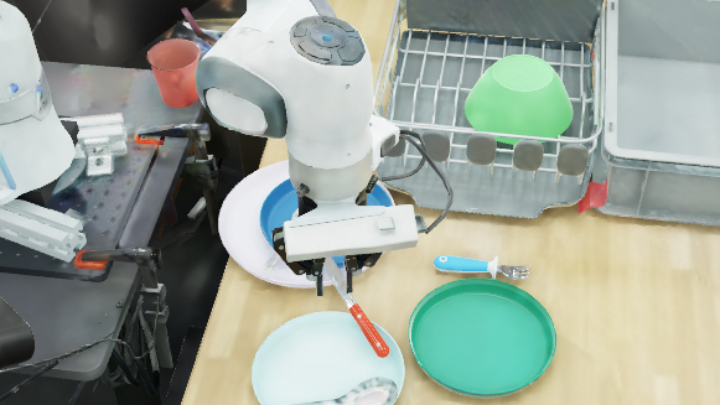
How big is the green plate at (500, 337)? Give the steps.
True span ≈ 18.3 cm
Opposite edges: (408, 338), (556, 338)
Apparent span = 556 - 408 = 148 px
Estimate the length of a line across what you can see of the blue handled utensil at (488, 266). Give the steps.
True span ≈ 12.8 cm
Opposite edges: (433, 263), (530, 269)
Apparent span = sqrt((530 - 433)^2 + (269 - 263)^2) = 97 px
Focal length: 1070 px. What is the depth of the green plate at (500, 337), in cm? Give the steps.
Distance from the camera = focal length * true span / apparent span = 1070 * 18.3 / 148 = 132.3 cm
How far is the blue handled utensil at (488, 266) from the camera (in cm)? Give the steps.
Distance from the camera = focal length * true span / apparent span = 1070 * 12.8 / 97 = 141.2 cm
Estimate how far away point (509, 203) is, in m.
1.489
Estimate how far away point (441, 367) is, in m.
1.319
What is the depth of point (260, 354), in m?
1.321
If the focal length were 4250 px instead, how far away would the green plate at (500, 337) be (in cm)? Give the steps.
Distance from the camera = focal length * true span / apparent span = 4250 * 18.3 / 148 = 525.5 cm
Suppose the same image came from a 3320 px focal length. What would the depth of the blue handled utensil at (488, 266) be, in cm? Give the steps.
Distance from the camera = focal length * true span / apparent span = 3320 * 12.8 / 97 = 438.1 cm
